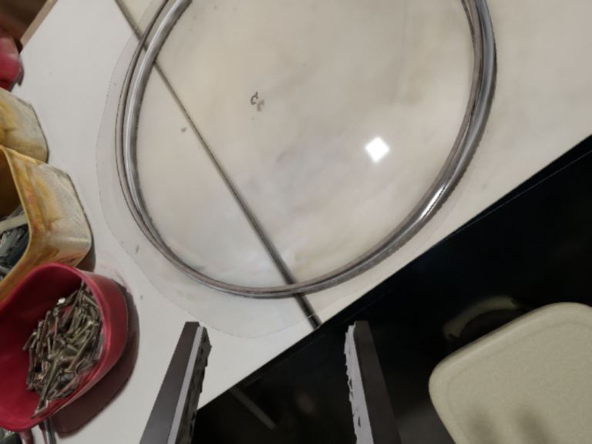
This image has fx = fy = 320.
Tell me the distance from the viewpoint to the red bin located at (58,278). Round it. 0.38 m
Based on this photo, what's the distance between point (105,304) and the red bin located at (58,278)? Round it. 0.09 m
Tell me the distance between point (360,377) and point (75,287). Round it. 0.43 m
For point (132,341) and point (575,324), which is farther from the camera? Point (575,324)
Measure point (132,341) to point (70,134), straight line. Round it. 0.32 m
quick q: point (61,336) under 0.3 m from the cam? No
